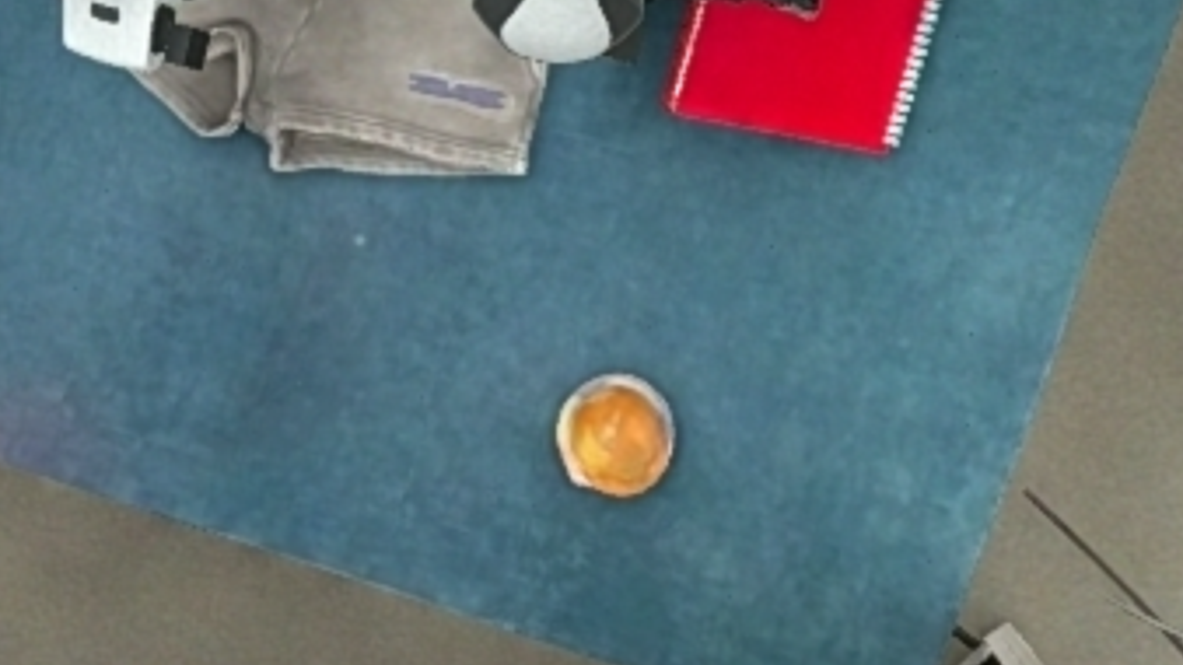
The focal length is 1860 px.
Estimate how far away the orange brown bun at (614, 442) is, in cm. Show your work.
Actual span ≈ 9.2 cm
Edge pixels: (614, 374), (614, 492)
Span in pixels = 492 − 374 = 118 px
Depth = focal length × actual span ÷ span in pixels = 1860 × 9.2 ÷ 118 = 145.0 cm
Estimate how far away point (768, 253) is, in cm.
141.7
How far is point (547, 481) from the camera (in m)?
1.465
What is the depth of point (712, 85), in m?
1.354
